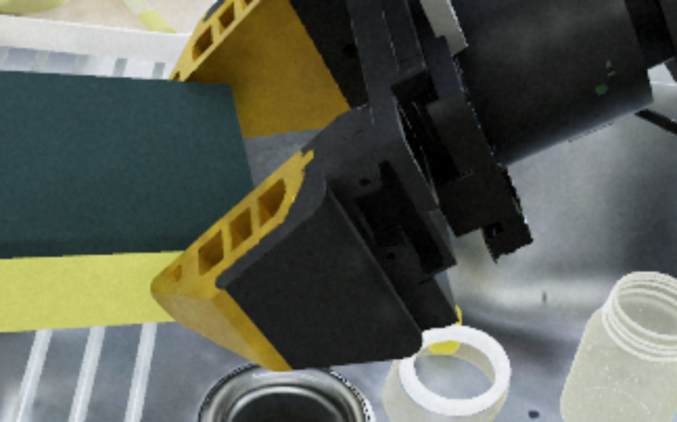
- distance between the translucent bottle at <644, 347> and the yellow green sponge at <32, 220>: 42 centimetres
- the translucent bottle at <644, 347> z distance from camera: 60 centimetres
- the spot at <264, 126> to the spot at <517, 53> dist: 11 centimetres
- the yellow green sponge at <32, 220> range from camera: 28 centimetres
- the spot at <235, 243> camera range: 27 centimetres
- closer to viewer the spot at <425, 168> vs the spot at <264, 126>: the spot at <425, 168>
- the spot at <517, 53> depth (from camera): 27 centimetres
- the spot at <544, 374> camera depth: 72 centimetres
